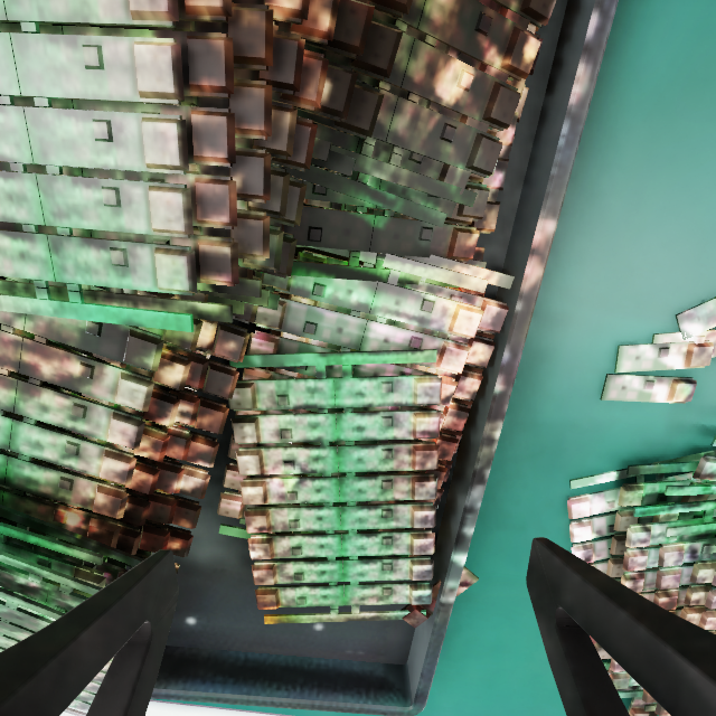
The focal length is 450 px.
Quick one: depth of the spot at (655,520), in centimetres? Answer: about 17.1 cm
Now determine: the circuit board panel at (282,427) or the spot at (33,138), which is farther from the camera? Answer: the circuit board panel at (282,427)
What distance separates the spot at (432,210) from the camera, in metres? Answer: about 0.125 m
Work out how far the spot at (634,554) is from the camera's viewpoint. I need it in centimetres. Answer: about 17.3 cm
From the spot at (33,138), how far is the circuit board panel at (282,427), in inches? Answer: about 3.7 in
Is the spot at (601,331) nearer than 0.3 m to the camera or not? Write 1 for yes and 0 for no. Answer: 1
